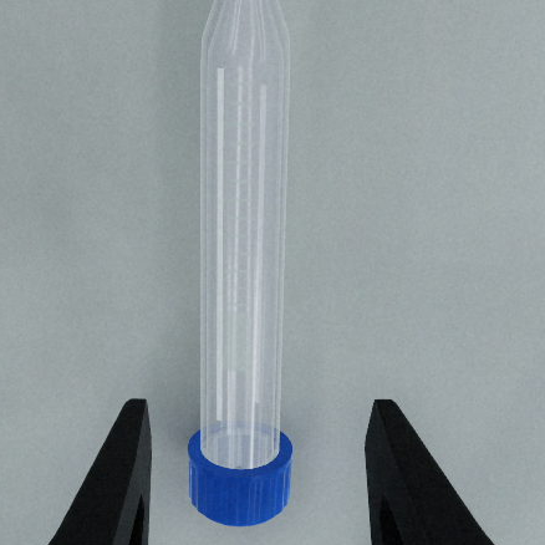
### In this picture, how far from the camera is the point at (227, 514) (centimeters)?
About 14.9 cm

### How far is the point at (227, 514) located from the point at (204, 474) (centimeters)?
About 0.9 cm

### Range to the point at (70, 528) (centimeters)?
About 9.5 cm

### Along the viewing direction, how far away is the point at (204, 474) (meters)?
About 0.148 m

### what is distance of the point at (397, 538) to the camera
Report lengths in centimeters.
About 12.1 cm

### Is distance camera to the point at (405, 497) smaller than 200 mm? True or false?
True

